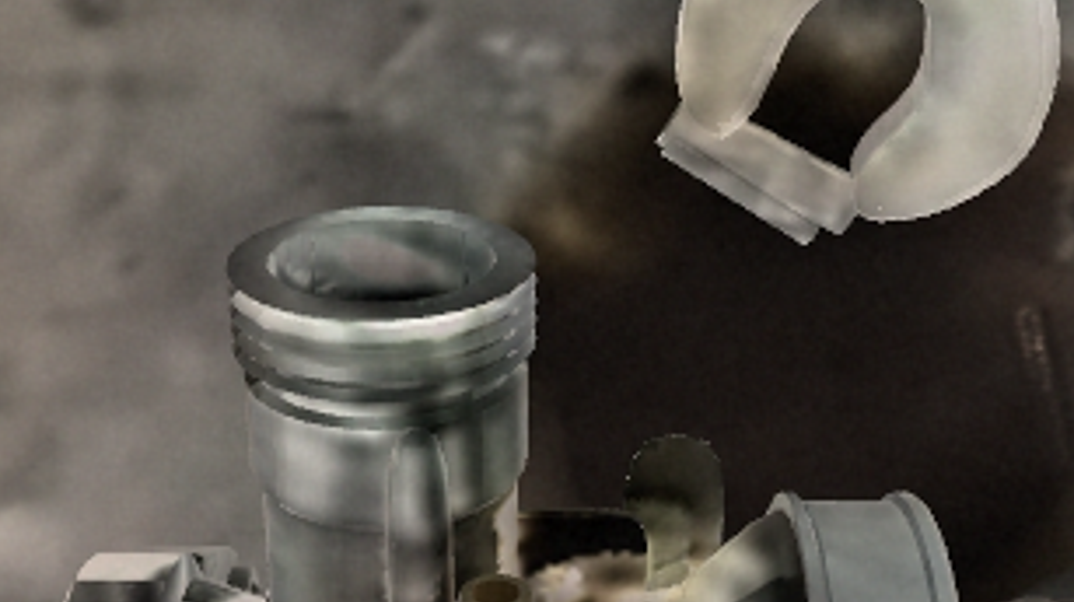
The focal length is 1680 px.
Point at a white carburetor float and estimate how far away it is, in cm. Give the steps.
Position in the image: (991, 5)
Edges: (682, 8), (1056, 70)
Size in pixels = sqrt((1056 - 682)^2 + (70 - 8)^2) = 379 px
Actual size: about 3.8 cm
Depth = focal length * actual size / size in pixels = 1680 * 3.8 / 379 = 16.8 cm
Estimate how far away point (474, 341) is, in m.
0.121
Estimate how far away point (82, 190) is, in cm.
16.1
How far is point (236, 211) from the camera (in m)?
0.177
